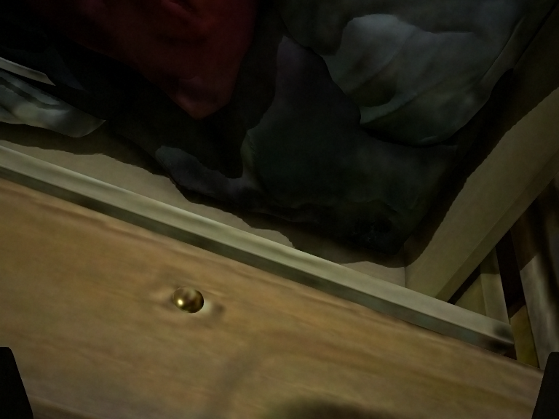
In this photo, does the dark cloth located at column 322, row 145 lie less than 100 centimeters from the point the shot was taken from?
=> Yes
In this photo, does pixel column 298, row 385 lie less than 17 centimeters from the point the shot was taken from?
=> No
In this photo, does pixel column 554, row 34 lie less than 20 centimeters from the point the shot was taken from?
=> No
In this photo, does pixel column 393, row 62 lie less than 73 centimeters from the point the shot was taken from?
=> Yes
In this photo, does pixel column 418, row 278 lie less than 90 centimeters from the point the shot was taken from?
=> Yes
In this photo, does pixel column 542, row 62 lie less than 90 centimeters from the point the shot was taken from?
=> Yes
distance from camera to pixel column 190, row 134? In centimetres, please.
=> 55.2 centimeters
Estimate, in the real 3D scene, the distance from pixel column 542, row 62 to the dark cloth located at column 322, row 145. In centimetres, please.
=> 18.0 centimeters
